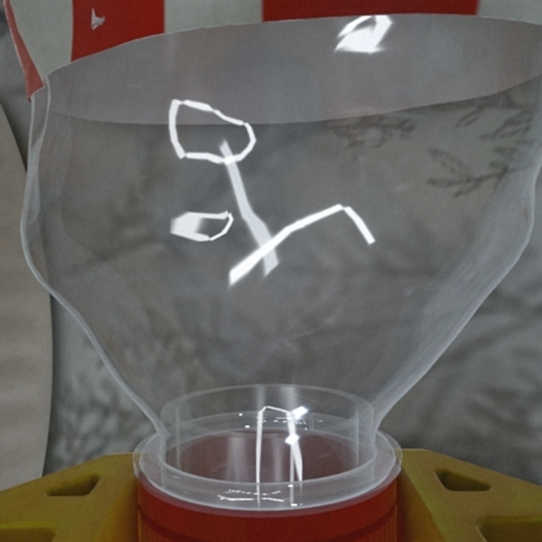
measured depth of the spot at pixel (18, 301) (cm): 11.5
measured depth of the spot at pixel (522, 540) (cm): 6.9
measured depth of the spot at pixel (26, 266) (cm): 11.8
measured depth of the spot at pixel (39, 368) (cm): 12.0
measured depth of the spot at pixel (425, 501) (cm): 7.1
measured depth of the spot at pixel (164, 1) (cm): 6.3
